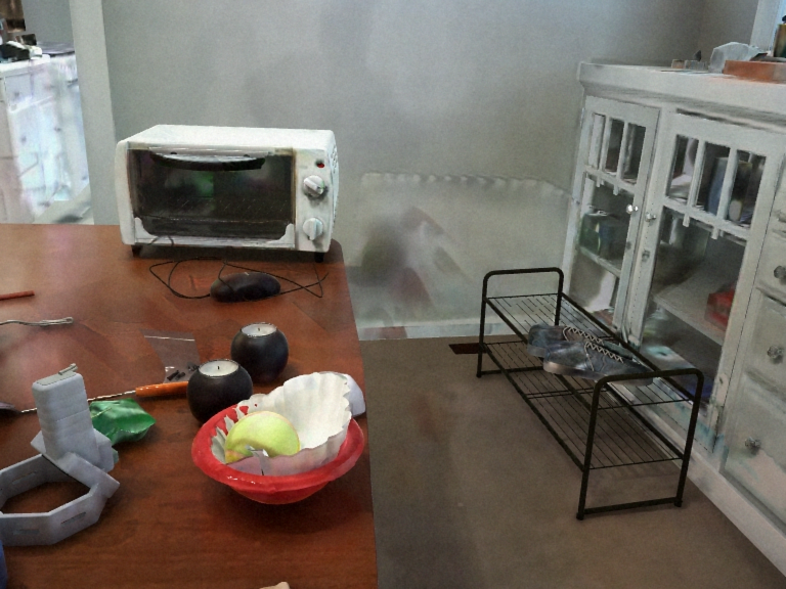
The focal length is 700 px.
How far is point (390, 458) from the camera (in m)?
2.018
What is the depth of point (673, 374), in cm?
170.3
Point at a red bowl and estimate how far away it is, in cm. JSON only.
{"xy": [208, 462], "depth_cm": 58.0}
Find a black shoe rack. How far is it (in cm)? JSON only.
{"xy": [579, 516], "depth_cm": 179.2}
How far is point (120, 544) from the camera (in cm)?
55.5
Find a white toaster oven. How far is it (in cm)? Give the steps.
Position in the image: (154, 197)
Edges: (114, 189), (338, 196)
Apparent size = sqrt((338 - 114)^2 + (196 - 189)^2) = 224 px
Physical size: about 37.5 cm
Depth = focal length * physical size / apparent size = 700 * 37.5 / 224 = 117.2 cm
